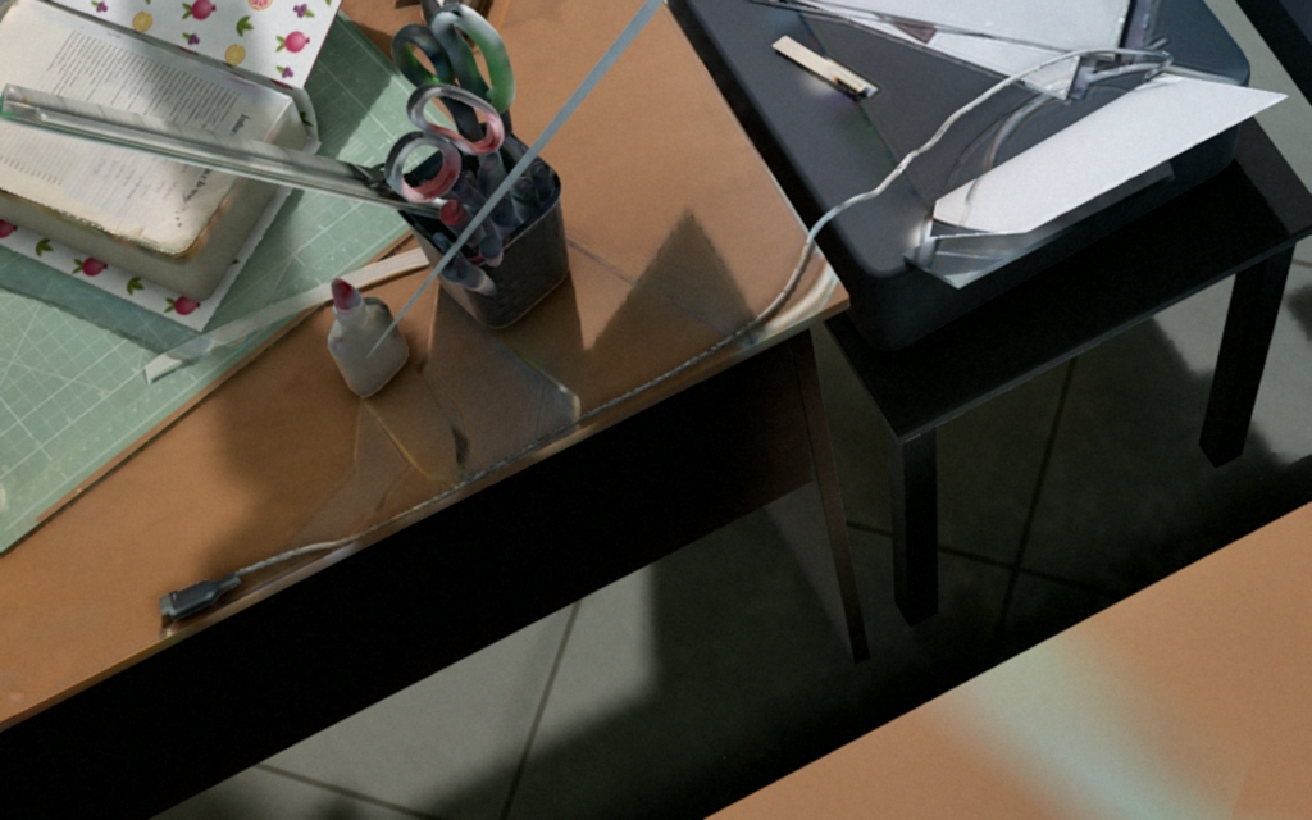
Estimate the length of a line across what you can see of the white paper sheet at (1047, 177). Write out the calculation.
Physical size ≈ 22.6 cm
Edges: (930, 238), (1226, 84)
Apparent size = √((1226 - 930)² + (238 - 84)²) = 334 px
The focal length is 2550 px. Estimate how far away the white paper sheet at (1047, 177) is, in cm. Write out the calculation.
Depth = focal length × physical size / apparent size = 2550 × 22.6 / 334 = 172.5 cm
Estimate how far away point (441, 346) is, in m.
1.623
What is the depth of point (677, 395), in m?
1.657
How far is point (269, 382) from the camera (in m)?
1.625
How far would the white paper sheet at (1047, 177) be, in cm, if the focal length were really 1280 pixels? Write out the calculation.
Depth = focal length × physical size / apparent size = 1280 × 22.6 / 334 = 86.6 cm
